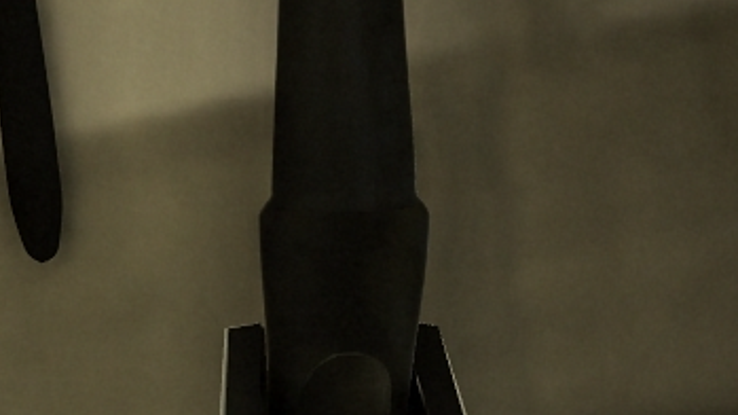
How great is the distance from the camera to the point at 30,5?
0.465 ft

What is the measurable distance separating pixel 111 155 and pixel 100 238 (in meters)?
0.023

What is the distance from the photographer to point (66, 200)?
16.6cm

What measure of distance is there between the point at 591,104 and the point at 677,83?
2.0cm

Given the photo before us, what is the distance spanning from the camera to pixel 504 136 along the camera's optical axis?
177mm

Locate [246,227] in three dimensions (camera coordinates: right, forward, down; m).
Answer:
(-0.031, 0.177, 0.005)

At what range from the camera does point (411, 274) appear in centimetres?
10.3

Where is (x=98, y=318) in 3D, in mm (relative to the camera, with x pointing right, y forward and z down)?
(-71, 182, 29)

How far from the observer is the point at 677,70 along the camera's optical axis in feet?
0.579

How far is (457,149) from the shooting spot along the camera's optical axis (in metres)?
0.176

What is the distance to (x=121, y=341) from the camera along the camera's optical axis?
7.31 inches

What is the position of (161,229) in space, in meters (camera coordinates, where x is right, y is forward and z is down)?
(-0.052, 0.173, 0.006)

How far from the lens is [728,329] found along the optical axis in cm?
21.2

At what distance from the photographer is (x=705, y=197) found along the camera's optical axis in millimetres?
193
